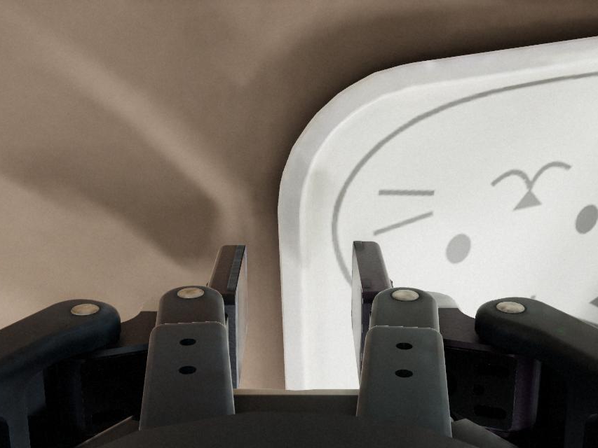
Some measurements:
Where along the depth axis is the spot at (192,121), counting from the camera? (in centimeters) Roughly is fine. Say it as you would aloud. Eighteen centimetres.
If you measured from the camera, would the spot at (525,416) or the spot at (217,211) be closer? The spot at (525,416).
Along the viewing direction, how far away is the spot at (542,101)? (in centimeters) Roughly is fine. Say it as you would aloud. Twenty-one centimetres.
How far away does the spot at (172,199) sit from the point where this was shot? (in centimeters) Roughly is fine. Say it as you would aloud. Nineteen centimetres.
Quick one: depth of the spot at (94,382)? (in centimeters) Roughly is fine. Say it as you would aloud. Fourteen centimetres.
How far is the spot at (430,42) from me, looking through this camera? (in centimeters) Roughly is fine. Say it as you would aloud. Nineteen centimetres.
need distance the spot at (94,382) to the spot at (217,211)
(in centimeters) Roughly is fine. Say it as you would aloud. Six centimetres.
